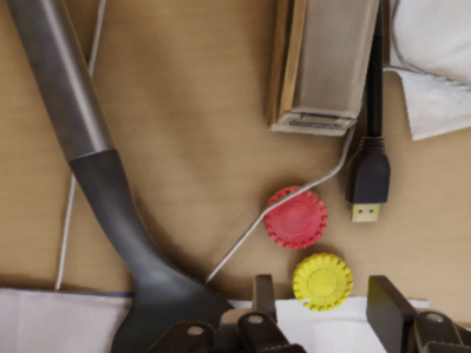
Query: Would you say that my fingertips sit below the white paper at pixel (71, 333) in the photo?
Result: no
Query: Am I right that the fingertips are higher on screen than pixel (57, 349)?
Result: yes
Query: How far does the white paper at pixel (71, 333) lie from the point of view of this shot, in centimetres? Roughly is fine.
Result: approx. 19 centimeters
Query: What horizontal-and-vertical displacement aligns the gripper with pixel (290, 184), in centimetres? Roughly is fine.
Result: 1 centimeter to the left, 4 centimeters up
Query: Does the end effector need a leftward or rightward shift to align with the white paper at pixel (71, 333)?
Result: left
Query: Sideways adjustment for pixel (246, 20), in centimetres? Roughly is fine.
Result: 3 centimeters to the left
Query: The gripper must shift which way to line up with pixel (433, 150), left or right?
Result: right
